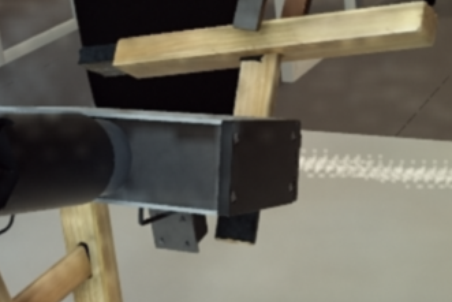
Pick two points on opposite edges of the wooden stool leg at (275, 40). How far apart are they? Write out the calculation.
Physical size ≈ 24.1 cm
Edge pixels: (77, 62), (438, 22)
Size in pixels = √((438 − 77)² + (62 − 22)²) = 363 px
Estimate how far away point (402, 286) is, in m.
0.959
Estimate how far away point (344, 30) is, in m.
0.616
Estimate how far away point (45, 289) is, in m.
0.750
